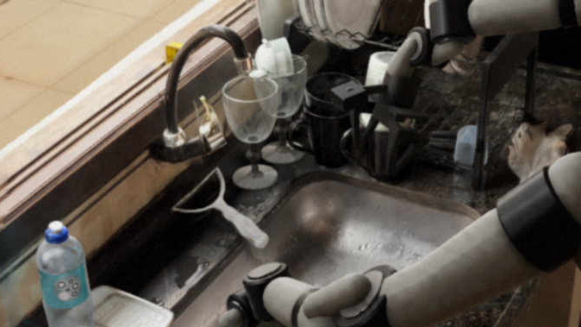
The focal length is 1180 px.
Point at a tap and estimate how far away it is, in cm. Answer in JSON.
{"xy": [171, 138], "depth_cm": 183.8}
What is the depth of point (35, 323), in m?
1.679
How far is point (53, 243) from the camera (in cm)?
153.7
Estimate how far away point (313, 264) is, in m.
2.059
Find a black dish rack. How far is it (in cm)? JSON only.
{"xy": [513, 57], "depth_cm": 198.5}
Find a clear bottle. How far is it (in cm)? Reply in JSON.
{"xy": [53, 267], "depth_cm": 153.8}
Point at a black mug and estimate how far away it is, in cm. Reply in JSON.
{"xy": [325, 133], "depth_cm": 202.6}
